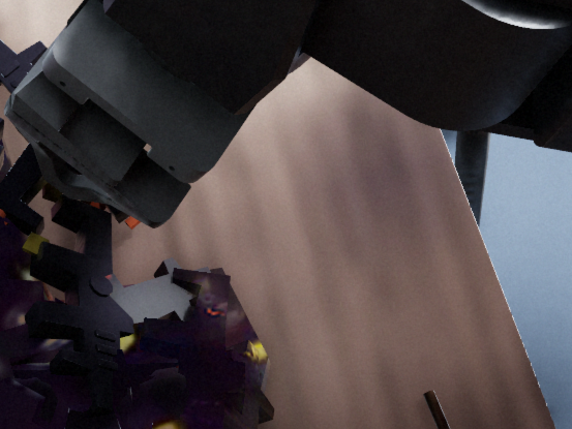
Q: The small toy gun at (91, 326) — depth?
1. 20 inches
2. 11 inches
A: 1
Q: At what distance from the camera does point (541, 184) appear?
1. 35 inches
2. 52 inches
3. 78 inches
A: 2
Q: In this picture, how far from the camera is the black toy gun at (26, 167)?
1. 5 inches
2. 21 inches
3. 10 inches
A: 2
Q: How far is point (32, 357) from me, looking through this camera?
1. 32 inches
2. 20 inches
A: 2
Q: Identify whichever of point (454, 60) and point (553, 257) lies farther from the camera.
1. point (553, 257)
2. point (454, 60)
A: 1
Q: Please report the distance between the lens and point (559, 94).
1. 9 inches
2. 3 inches
3. 16 inches
4. 5 inches
A: 3
